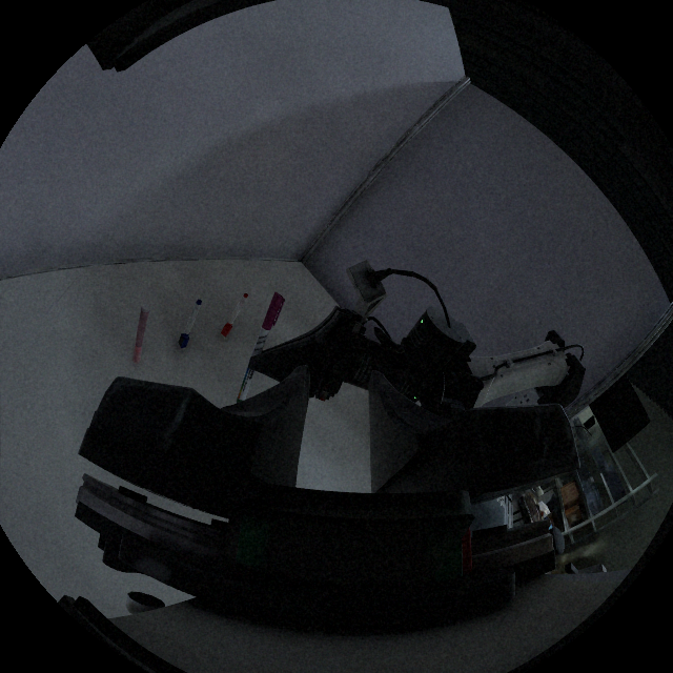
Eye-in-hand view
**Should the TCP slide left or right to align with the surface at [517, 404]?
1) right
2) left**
1) right

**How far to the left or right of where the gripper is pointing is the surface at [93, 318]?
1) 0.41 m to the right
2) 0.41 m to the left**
2) 0.41 m to the left

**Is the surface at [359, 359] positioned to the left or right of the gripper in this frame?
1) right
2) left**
1) right

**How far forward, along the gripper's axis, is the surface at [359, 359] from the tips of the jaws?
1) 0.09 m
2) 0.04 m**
1) 0.09 m

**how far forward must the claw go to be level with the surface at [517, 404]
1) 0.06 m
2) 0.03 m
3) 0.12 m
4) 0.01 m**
3) 0.12 m

